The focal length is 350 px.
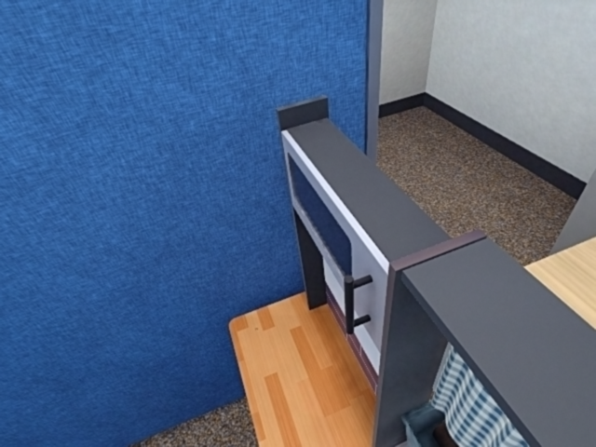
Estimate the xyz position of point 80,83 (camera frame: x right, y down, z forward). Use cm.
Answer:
(-30.4, -19.6, 49.4)

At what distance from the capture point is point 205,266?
78.9 centimetres

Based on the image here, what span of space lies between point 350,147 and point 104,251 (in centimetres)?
50.5

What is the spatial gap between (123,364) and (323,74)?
834mm

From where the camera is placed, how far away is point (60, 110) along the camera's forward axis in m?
0.506

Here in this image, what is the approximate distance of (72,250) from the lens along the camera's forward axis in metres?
0.648

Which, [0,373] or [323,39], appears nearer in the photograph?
[323,39]

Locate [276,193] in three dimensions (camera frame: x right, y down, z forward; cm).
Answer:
(-4.5, -6.3, 73.2)

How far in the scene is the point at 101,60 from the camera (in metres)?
0.486

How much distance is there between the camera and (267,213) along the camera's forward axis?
75.8 cm

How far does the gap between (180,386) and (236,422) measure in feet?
0.941

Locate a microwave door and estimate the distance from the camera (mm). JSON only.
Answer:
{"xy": [368, 302], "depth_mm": 403}

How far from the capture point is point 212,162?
63.9 cm

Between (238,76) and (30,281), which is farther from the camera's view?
(30,281)

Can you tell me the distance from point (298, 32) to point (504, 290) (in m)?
0.480

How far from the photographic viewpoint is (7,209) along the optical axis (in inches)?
22.20

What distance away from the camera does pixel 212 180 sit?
26.05 inches
